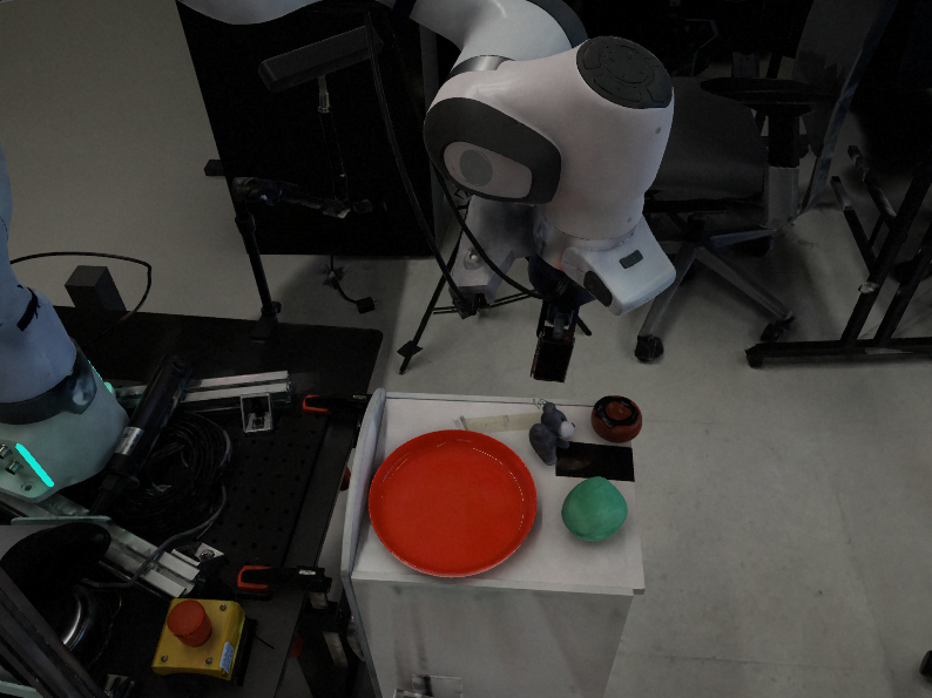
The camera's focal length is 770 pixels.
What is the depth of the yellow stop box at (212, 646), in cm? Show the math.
Real size ≈ 9.8 cm
Edges: (161, 634), (249, 656)
Size in the image = sqrt((249 - 161)^2 + (656 - 634)^2) = 91 px
Distance = focal length * real size / size in the image = 770 * 9.8 / 91 = 82.9 cm
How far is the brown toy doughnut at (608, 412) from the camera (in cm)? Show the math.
Real size ≈ 5.9 cm
Edges: (590, 419), (641, 419)
Size in the image = 641 - 590 = 51 px
Distance = focal length * real size / size in the image = 770 * 5.9 / 51 = 89.1 cm
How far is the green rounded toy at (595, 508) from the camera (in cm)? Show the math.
Real size ≈ 6.6 cm
Edges: (571, 533), (616, 488)
Size in the image = sqrt((616 - 571)^2 + (533 - 488)^2) = 64 px
Distance = focal length * real size / size in the image = 770 * 6.6 / 64 = 79.4 cm
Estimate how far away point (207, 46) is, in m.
2.005
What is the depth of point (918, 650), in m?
1.528
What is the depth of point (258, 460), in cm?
101.8
